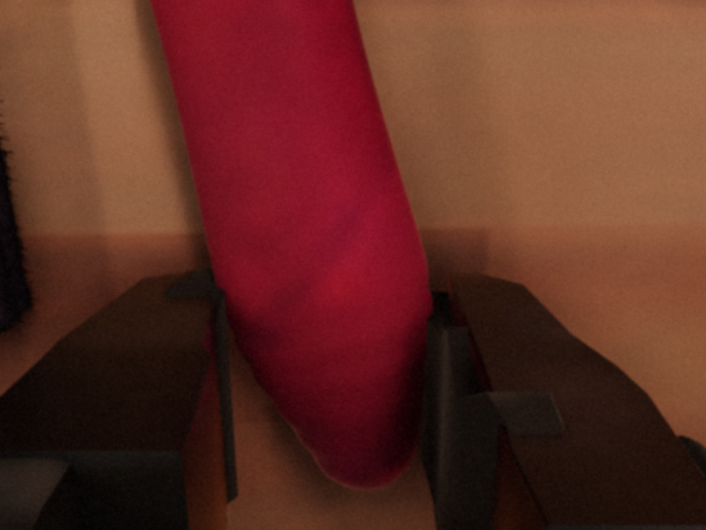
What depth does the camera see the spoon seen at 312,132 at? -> 6.8 centimeters.
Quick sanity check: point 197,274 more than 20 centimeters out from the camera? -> No.
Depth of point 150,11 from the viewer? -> 8.7 centimeters.
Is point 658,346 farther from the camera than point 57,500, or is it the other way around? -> Point 658,346.
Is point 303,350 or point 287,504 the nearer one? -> Point 303,350.
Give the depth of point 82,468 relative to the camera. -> 4.9 centimeters.
